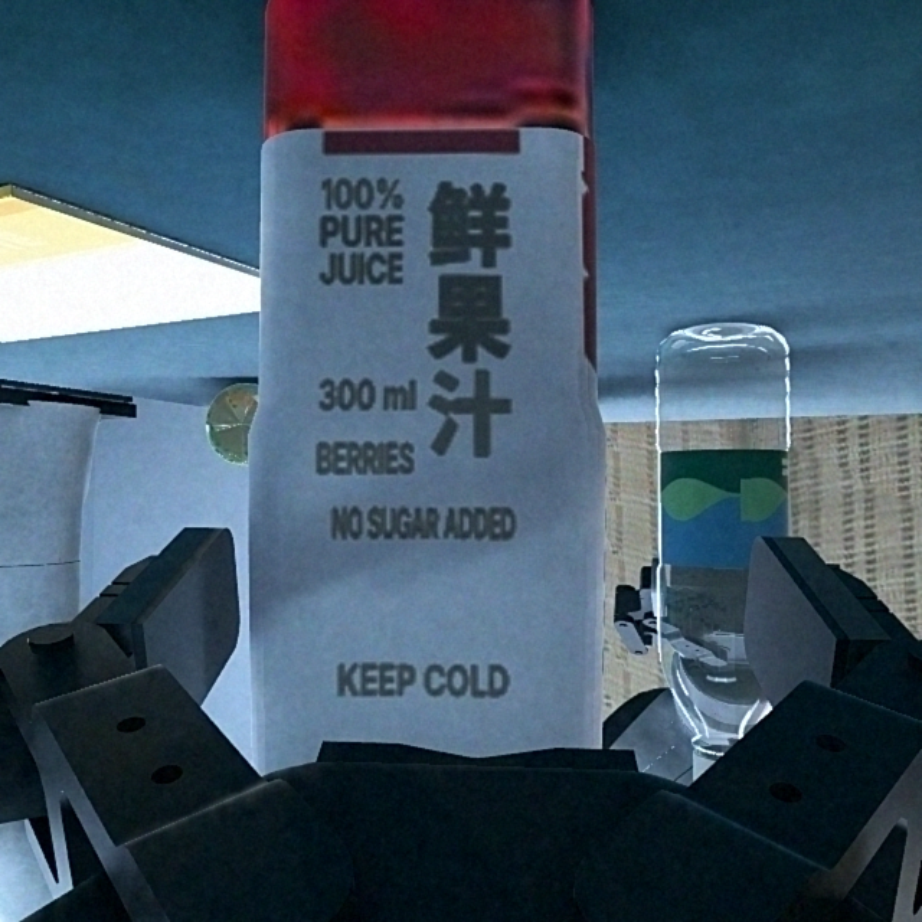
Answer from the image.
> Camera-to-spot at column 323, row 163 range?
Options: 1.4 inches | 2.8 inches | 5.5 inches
5.5 inches
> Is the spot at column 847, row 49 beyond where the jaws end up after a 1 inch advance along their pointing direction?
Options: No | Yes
Yes
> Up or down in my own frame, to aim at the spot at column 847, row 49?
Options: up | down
up
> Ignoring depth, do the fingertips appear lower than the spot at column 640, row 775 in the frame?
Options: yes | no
no
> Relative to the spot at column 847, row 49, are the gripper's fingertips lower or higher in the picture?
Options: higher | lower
lower
